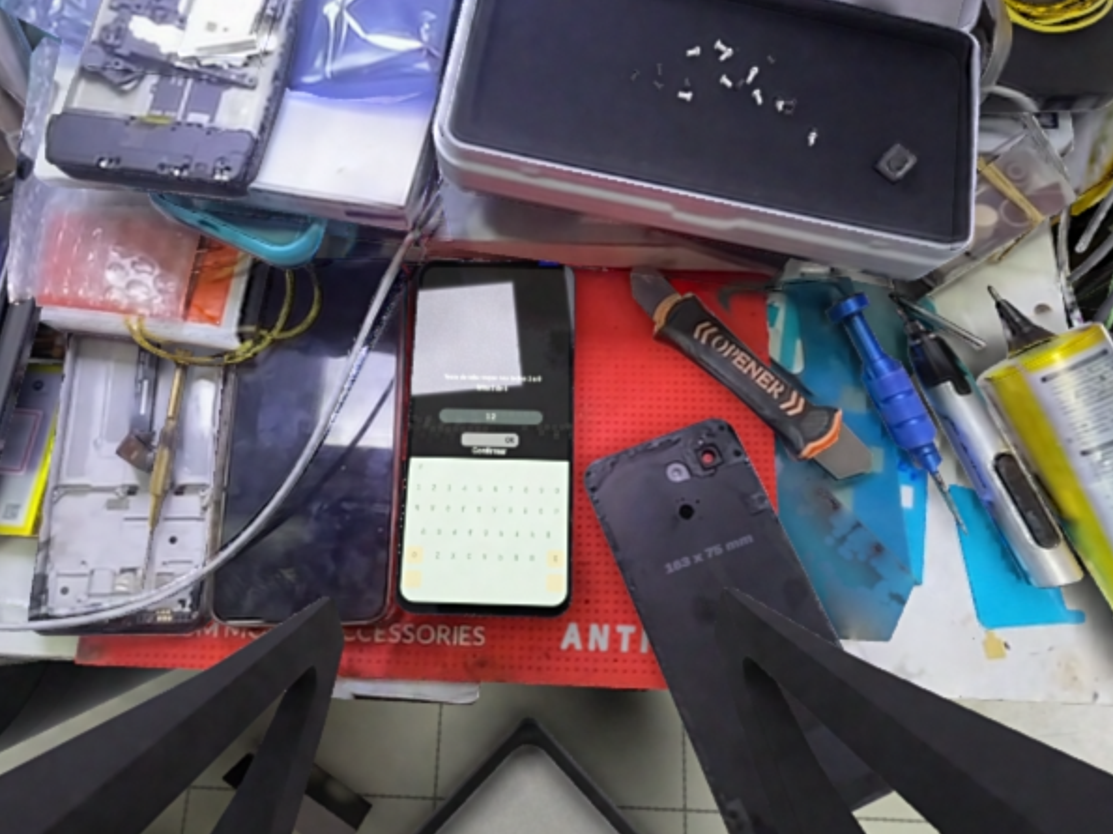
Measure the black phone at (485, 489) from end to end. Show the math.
Real span ≈ 16.2 cm
Edge pixels: (482, 616), (491, 260)
Span in pixels = √((491 - 482)² + (616 - 260)²) = 356 px
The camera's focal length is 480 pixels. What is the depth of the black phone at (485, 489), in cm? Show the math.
Distance = focal length · real span / span in pixels = 480 · 16.2 / 356 = 21.8 cm
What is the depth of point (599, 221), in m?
0.190
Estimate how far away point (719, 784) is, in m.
0.189
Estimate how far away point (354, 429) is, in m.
0.214
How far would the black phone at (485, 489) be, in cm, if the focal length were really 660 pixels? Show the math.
Distance = focal length · real span / span in pixels = 660 · 16.2 / 356 = 30.0 cm
